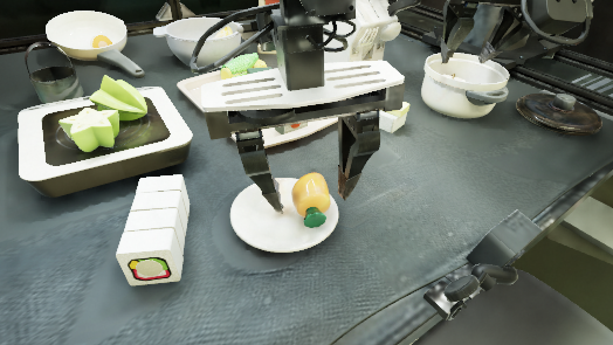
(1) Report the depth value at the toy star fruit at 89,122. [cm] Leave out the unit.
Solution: 34.9
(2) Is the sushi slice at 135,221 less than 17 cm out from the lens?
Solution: No
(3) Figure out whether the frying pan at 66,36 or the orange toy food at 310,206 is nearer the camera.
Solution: orange toy food
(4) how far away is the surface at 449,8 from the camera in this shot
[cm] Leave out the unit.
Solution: 46.7
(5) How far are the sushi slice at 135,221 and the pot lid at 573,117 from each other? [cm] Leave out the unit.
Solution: 56.2
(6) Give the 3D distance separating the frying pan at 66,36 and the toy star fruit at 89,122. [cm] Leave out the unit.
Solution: 40.5
